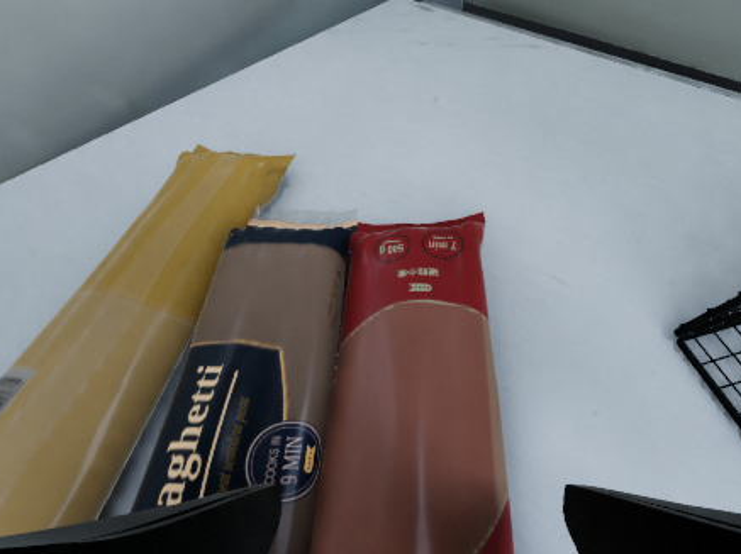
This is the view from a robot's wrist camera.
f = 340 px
Q1. Given the gripper's current pointing direction, how far ahead of the fingertips is the red pasta bag near (417, 344)?
[a] 14cm [b] 7cm
A1. b

Q2. Operator check: the spot at (555, 419) left or right of TCP?
[a] right [b] left
A2. a

Q3. How long is a straight line from the fingertips to the spot at (263, 68)?
[a] 67cm [b] 44cm
A3. b

Q4. How far does the arm still need to advance before the fingertips are even with the spot at (555, 419)?
[a] 6cm [b] 13cm [c] 27cm [d] 3cm
A4. a

Q5. in gripper frame, up/down to the red pasta bag near (417, 344) in cm?
A5. 1cm up

